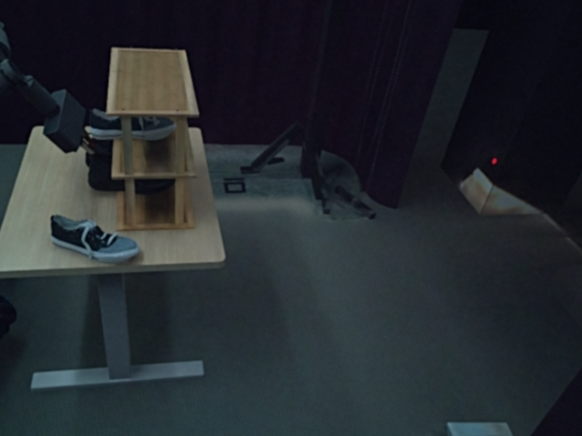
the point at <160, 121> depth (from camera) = 158 cm
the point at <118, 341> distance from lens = 163 cm
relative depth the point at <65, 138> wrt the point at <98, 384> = -43 cm
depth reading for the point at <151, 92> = 142 cm
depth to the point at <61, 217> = 141 cm
